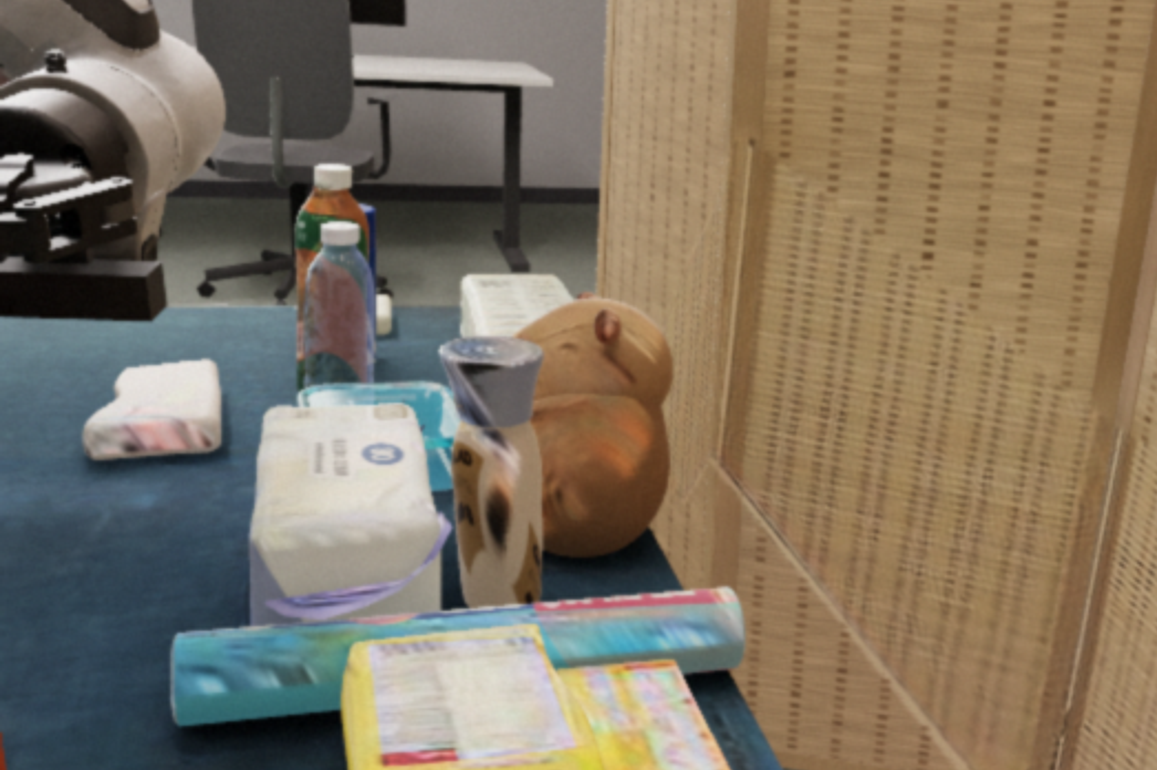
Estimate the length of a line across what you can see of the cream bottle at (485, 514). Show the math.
Actual size ≈ 5.0 cm
Edges: (455, 514), (541, 514)
Apparent size = 541 − 455 = 86 px
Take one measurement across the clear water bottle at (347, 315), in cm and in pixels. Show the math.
Actual size ≈ 5.5 cm
Edges: (305, 315), (373, 315)
Apparent size = 373 − 305 = 68 px
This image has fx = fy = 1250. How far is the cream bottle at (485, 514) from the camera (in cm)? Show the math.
Distance = focal length × actual size ÷ apparent size = 1250 × 5.0 ÷ 86 = 72.7 cm
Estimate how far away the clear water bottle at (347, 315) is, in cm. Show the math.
Distance = focal length × actual size ÷ apparent size = 1250 × 5.5 ÷ 68 = 101.1 cm
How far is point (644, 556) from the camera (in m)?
0.854
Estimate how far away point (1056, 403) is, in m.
1.580
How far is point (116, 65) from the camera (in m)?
0.684
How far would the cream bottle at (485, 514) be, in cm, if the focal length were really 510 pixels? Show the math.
Distance = focal length × actual size ÷ apparent size = 510 × 5.0 ÷ 86 = 29.7 cm
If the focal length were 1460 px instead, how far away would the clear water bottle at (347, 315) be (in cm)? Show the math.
Distance = focal length × actual size ÷ apparent size = 1460 × 5.5 ÷ 68 = 118.1 cm
